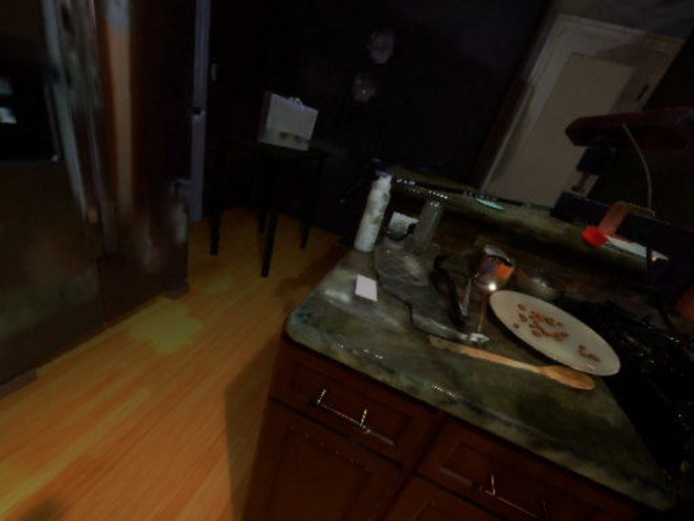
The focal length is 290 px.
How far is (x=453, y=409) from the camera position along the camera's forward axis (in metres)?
0.425

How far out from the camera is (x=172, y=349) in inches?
56.55

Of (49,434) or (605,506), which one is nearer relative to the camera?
(605,506)

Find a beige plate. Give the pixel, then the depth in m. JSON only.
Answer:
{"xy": [609, 364], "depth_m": 0.574}

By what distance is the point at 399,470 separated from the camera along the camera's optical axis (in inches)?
20.97

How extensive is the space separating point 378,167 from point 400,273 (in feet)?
1.014

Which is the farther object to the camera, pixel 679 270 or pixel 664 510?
pixel 664 510

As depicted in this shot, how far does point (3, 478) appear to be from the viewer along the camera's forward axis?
0.888m

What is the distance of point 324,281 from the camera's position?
59.7cm

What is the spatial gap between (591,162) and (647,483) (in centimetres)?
42.3

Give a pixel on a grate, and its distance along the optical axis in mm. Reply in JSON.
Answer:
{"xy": [651, 361], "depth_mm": 553}

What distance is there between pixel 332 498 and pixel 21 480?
1008mm

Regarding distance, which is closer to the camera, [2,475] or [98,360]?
[2,475]

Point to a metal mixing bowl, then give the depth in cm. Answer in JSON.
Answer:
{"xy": [542, 280], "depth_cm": 84.2}

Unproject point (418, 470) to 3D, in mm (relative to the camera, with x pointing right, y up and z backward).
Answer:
(126, -370, -519)

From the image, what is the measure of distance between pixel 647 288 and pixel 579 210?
0.737 m

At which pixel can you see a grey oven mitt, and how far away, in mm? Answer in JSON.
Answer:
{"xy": [429, 300], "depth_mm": 620}

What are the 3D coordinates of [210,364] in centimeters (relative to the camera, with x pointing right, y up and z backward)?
(-65.8, -50.1, -142.0)

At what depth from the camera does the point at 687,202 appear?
125.5 cm

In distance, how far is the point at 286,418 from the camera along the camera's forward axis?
58.1 cm

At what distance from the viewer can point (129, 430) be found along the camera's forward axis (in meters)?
1.085
